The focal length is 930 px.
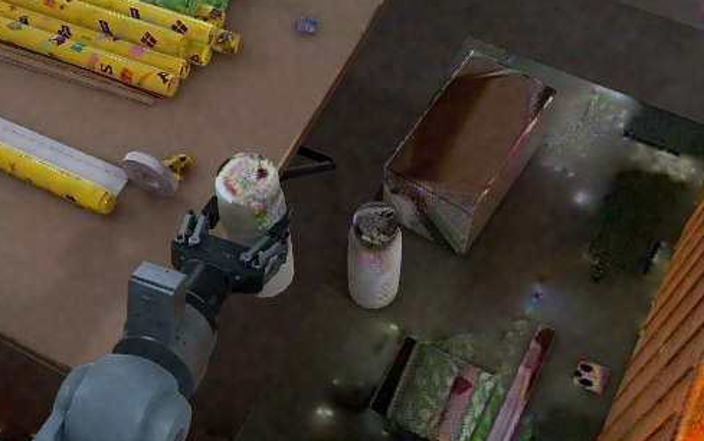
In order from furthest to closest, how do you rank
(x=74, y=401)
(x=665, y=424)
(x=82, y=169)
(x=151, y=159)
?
(x=82, y=169)
(x=151, y=159)
(x=665, y=424)
(x=74, y=401)

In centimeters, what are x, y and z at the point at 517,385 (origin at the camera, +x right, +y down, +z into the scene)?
(21.8, 21.7, 124.0)

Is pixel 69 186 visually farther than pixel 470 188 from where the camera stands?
No

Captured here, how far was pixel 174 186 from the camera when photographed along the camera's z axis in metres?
1.087

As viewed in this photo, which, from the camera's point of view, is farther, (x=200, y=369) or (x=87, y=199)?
(x=87, y=199)

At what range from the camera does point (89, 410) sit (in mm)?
674

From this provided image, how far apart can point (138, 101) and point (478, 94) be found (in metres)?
0.476

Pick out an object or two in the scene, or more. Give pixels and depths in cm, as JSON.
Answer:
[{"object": "brown box", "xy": [451, 202], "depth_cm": 124.5}, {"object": "green packet", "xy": [436, 404], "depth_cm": 123.4}, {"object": "white flask", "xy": [248, 215], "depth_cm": 87.1}, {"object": "yellow paper roll", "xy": [25, 153], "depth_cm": 112.4}]

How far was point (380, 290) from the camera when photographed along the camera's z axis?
4.124 feet

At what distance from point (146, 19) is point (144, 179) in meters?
0.233

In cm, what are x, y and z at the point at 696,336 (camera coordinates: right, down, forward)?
(32.7, 11.0, 90.3)

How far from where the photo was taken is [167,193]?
1.105m

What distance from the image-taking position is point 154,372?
0.704 metres

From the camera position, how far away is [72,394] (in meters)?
0.694

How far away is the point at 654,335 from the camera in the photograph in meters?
1.156

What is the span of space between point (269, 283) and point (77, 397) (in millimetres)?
337

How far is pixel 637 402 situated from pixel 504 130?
421mm

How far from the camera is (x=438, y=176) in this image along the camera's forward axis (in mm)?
1263
